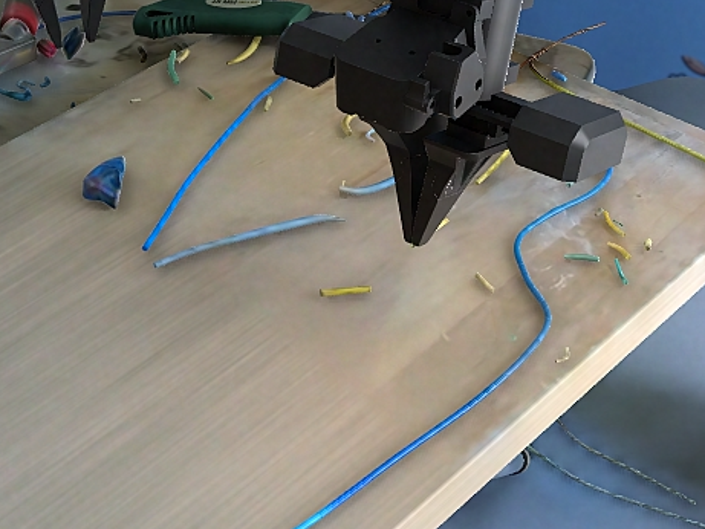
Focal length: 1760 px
Input: Say which is nearer to the lens: the pale blue wire offcut seen at x=312, y=217 or the green utility knife seen at x=265, y=20.
Output: the pale blue wire offcut
Input: how far away is the blue scrap seen at x=97, y=182 from the camera in this shot
Roughly is fine.
Output: about 1.05 metres
Input: Quick one: depth of the spot at pixel x=320, y=223? Roughly is fine.
Output: about 1.04 metres
Input: Is the spot at pixel x=537, y=274 more in the foreground than the spot at pixel x=626, y=462?
Output: yes
Input: Tell me which of the spot at pixel x=667, y=450 and the spot at pixel x=354, y=141 is more distant from the lens.
Output: the spot at pixel x=667, y=450
Input: Straight-line distance, the pale blue wire offcut seen at x=312, y=217 to the blue scrap seen at x=97, y=182? Roughly is fine.
Output: about 0.13 metres
Input: Less than 0.39 metres between the lens and the spot at pixel x=526, y=428?
Output: no
Input: Where along the depth axis is the spot at pixel x=439, y=434, counting from the camera? Roughly is fine.
Output: about 0.90 metres
